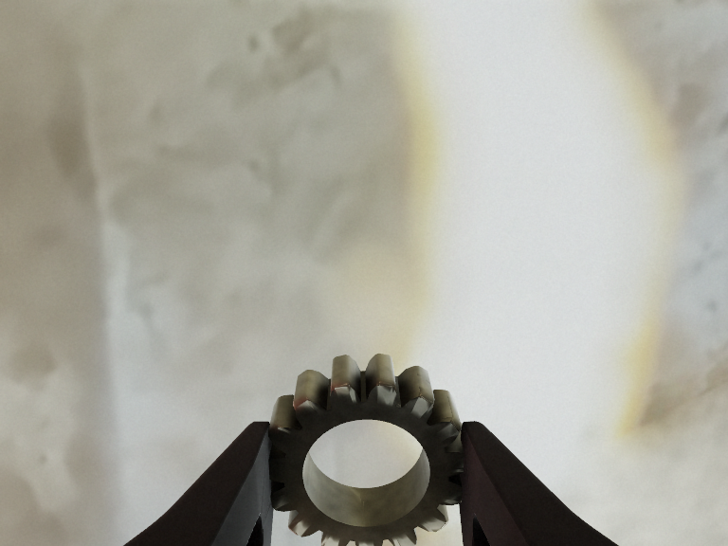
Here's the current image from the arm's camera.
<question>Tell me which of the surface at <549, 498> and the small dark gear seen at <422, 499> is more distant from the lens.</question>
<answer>small dark gear seen at <422, 499></answer>
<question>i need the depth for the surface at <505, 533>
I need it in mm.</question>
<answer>81</answer>
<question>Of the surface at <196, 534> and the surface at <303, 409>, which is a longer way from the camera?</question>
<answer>surface at <303, 409></answer>
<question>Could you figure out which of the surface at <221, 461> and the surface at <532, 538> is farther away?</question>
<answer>surface at <221, 461></answer>
